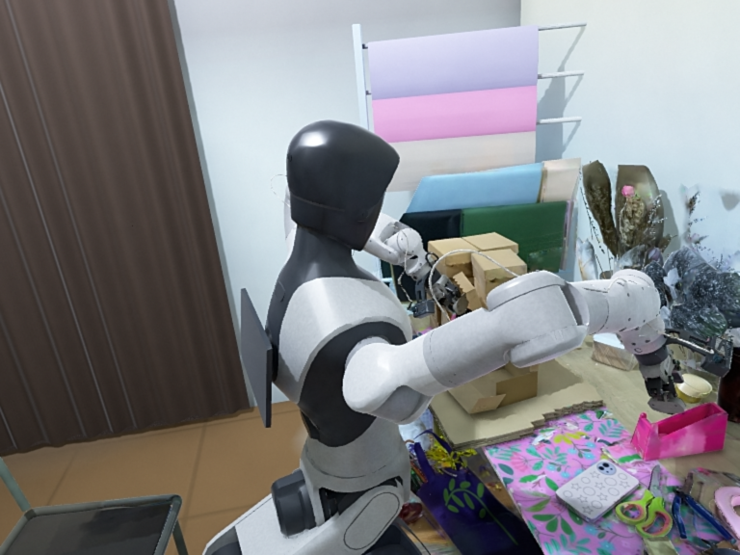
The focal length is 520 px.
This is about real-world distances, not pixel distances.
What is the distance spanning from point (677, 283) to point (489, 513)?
1.015 meters

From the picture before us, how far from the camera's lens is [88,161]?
2.155 meters

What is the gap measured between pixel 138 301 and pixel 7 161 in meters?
0.751

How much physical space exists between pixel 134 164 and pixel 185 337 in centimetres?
81.4

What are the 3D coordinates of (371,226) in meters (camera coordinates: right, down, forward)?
(0.003, -0.096, 0.985)

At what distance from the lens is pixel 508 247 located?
1.516m

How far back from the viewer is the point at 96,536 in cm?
139.8

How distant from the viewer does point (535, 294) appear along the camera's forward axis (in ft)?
2.204

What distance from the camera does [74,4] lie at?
1943mm

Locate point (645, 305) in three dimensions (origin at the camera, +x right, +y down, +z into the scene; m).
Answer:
(0.442, 0.046, 0.835)

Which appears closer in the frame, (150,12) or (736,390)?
(736,390)

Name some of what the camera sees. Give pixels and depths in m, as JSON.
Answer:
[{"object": "phone", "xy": [596, 501], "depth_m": 0.954}, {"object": "blue handled pliers", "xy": [681, 494], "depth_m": 0.953}, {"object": "flat brown cardboard", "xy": [514, 417], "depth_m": 1.182}, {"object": "hot pink tape dispenser", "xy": [654, 442], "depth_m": 1.035}]

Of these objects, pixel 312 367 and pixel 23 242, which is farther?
pixel 23 242

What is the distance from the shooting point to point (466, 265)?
1491mm

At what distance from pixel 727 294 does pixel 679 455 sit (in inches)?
14.86

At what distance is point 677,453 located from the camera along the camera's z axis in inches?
41.36

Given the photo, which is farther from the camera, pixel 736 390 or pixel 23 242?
pixel 23 242

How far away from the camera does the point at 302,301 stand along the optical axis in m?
0.947
